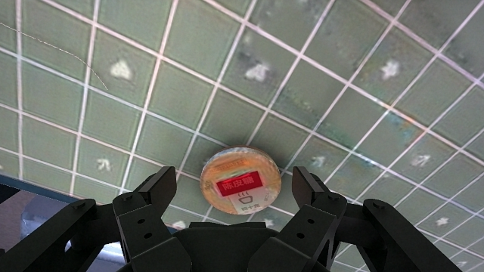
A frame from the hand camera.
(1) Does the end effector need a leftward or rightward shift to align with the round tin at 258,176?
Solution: Right
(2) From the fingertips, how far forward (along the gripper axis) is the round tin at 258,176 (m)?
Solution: About 0.033 meters
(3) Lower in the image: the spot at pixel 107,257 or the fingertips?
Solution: The spot at pixel 107,257
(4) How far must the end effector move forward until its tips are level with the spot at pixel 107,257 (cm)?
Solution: About 12.8 centimeters
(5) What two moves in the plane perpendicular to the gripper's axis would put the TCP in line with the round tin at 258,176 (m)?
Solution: 0.021 meters right, 0.018 meters down
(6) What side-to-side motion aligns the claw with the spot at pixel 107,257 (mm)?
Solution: 224 millimeters left
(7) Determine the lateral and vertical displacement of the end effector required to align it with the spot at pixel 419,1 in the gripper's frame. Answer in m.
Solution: 0.130 meters right, 0.123 meters up
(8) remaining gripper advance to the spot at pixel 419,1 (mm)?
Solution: About 18 millimeters
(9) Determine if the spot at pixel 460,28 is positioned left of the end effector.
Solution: No
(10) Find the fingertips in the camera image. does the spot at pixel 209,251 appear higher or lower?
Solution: Lower
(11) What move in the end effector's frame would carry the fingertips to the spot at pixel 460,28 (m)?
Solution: 0.167 meters right, 0.107 meters up, 0.022 meters forward
